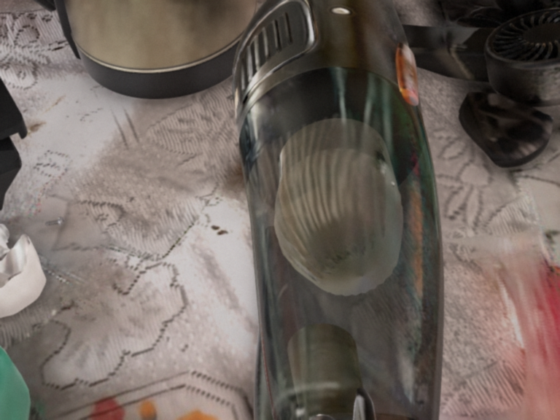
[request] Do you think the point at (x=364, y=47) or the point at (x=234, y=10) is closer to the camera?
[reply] The point at (x=364, y=47).
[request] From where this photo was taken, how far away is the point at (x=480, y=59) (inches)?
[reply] 23.4 inches.
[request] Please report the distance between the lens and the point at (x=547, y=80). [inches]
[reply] 21.7 inches.
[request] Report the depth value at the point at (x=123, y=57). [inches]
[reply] 23.7 inches.
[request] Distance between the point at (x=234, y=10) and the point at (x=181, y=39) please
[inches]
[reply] 1.8 inches.
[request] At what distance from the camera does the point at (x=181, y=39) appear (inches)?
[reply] 23.2 inches.
